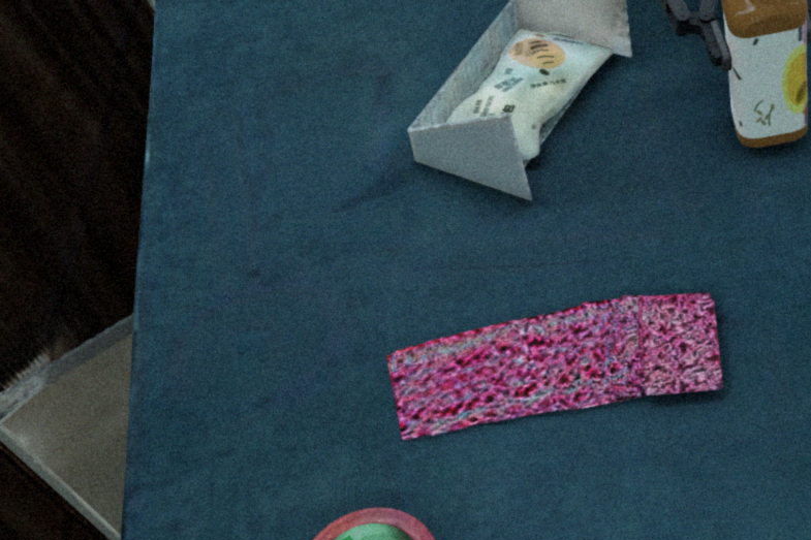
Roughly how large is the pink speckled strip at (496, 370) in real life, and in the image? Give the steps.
True span ≈ 6.9 cm
Edge pixels: (460, 373), (547, 368)
Span in the image = √((547 - 460)² + (373 - 368)²) = 87 px
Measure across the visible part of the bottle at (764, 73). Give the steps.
True span ≈ 6.4 cm
Edge pixels: (728, 73), (806, 73)
Span in the image = 806 - 728 = 78 px
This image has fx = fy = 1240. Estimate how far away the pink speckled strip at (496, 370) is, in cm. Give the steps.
Depth = focal length × true span / span in the image = 1240 × 6.9 / 87 = 98.3 cm
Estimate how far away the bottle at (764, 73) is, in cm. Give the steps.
Depth = focal length × true span / span in the image = 1240 × 6.4 / 78 = 101.7 cm
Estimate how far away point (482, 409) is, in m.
0.95
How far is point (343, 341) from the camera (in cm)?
101.6
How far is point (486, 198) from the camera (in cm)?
108.7
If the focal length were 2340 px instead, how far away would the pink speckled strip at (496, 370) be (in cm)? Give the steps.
Depth = focal length × true span / span in the image = 2340 × 6.9 / 87 = 185.6 cm
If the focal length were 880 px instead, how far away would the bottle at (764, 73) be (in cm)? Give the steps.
Depth = focal length × true span / span in the image = 880 × 6.4 / 78 = 72.2 cm
